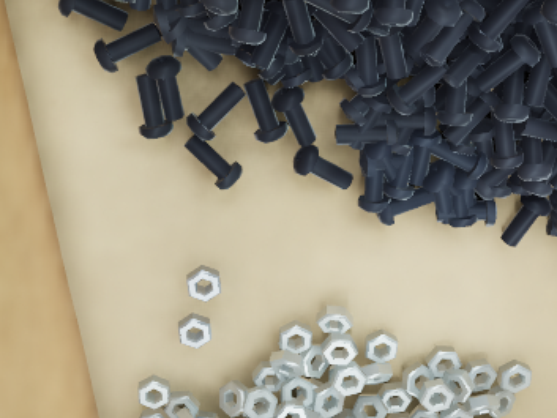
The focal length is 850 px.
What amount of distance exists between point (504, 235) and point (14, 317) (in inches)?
3.97

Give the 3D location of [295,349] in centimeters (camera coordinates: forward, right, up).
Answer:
(18.9, 0.4, -3.1)

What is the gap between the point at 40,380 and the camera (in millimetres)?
172

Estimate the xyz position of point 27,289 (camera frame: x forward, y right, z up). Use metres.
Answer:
(0.166, -0.049, -0.016)

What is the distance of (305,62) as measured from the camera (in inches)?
6.25

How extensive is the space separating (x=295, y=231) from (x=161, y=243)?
2.8 centimetres

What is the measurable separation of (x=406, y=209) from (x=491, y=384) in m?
0.051

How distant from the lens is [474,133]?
0.167 m

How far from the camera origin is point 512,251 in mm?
187

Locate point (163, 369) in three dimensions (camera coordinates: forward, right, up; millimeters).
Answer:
(193, -26, -36)

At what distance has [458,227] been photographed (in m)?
0.183

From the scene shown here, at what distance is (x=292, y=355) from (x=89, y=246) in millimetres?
49

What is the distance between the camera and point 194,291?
0.593 feet

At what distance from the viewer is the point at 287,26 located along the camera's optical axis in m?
0.156

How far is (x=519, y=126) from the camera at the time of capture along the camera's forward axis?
0.539 feet

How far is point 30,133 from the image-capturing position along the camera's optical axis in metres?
0.163
